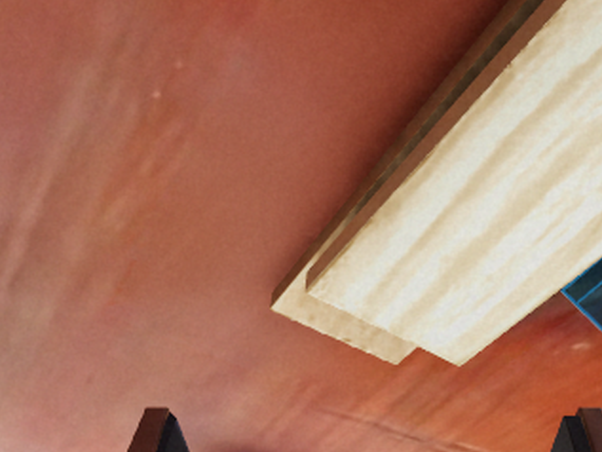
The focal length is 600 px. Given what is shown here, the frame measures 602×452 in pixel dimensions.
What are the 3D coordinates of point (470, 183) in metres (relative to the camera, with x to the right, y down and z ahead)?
(0.034, -0.008, 0.117)

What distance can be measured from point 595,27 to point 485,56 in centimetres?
2.3

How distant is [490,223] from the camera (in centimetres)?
12.3

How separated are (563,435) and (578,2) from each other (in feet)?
0.251

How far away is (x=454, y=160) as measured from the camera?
11.4cm

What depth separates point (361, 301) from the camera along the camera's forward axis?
0.140 m

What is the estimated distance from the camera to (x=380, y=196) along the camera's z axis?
12.5cm

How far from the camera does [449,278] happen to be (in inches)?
5.24

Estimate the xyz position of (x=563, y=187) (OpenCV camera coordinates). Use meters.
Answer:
(0.052, -0.008, 0.116)

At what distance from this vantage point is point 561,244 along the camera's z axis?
12.4cm

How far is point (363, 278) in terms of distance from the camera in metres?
0.135

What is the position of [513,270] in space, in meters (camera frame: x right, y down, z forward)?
(0.048, 0.010, 0.130)

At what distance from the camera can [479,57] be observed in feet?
0.383

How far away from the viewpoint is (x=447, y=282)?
0.134m

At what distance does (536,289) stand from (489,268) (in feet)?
0.044
